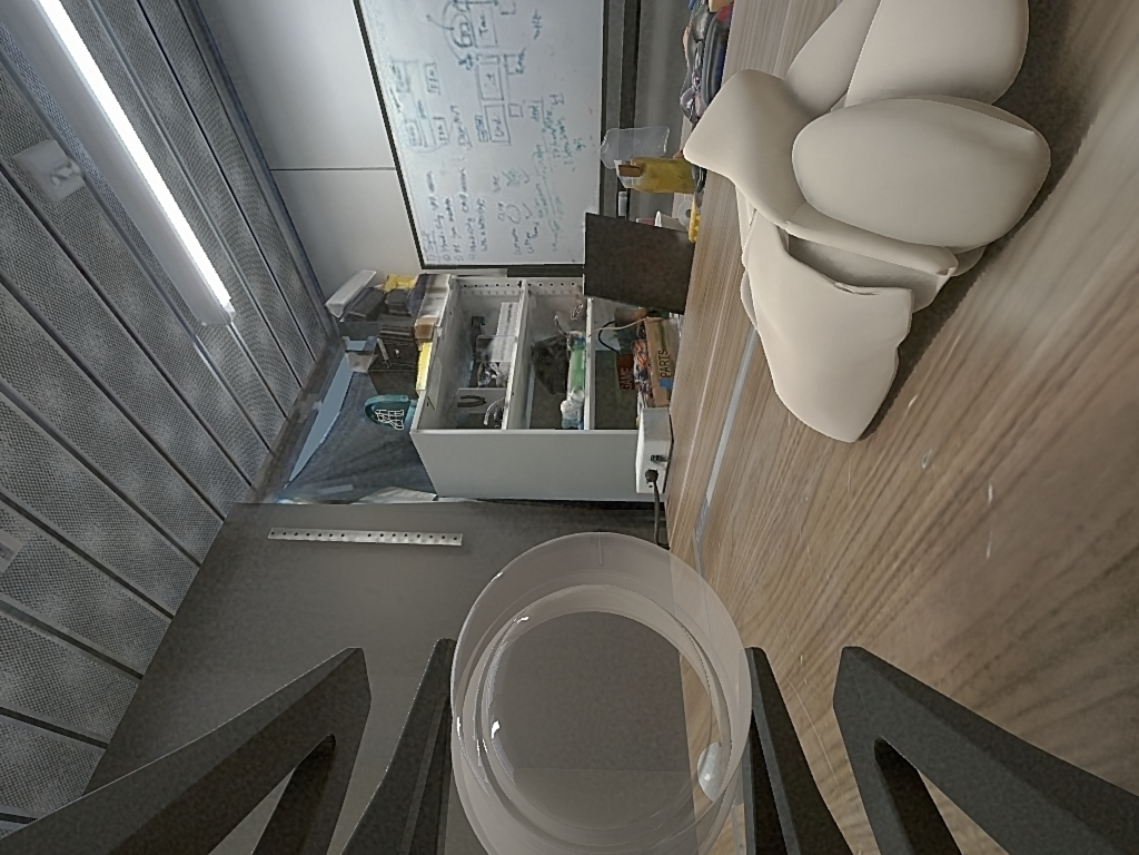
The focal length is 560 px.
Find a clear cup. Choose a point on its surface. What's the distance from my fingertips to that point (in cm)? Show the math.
Where the fingertips would meet: pixel (596, 674), depth ≈ 10.6 cm
Clear cup: pixel (554, 728), depth ≈ 10.8 cm
Ahead = object depth - fingertip depth = 10.8 - 10.6 = 0.2 cm
Right of the fingertips ≈ -0.8 cm
Down from the fingertips ≈ 1.1 cm
Total distance = √(ahead² + right² + down²) = √(0.2² + (-0.8)² + 1.1²) = 1.4 cm
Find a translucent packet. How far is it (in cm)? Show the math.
Position in the image: (645, 168)
Edges: (645, 192), (648, 126)
Size in pixels = √((648 - 645)² + (192 - 126)²) = 66 px
Physical size ≈ 9.6 cm
Distance from the camera = focal length × physical size / size in pixels = 560 × 9.6 / 66 = 81.5 cm
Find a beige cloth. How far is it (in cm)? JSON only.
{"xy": [900, 212], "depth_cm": 17.0}
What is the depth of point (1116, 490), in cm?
13.6
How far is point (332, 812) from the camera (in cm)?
9.5
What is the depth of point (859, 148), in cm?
16.6
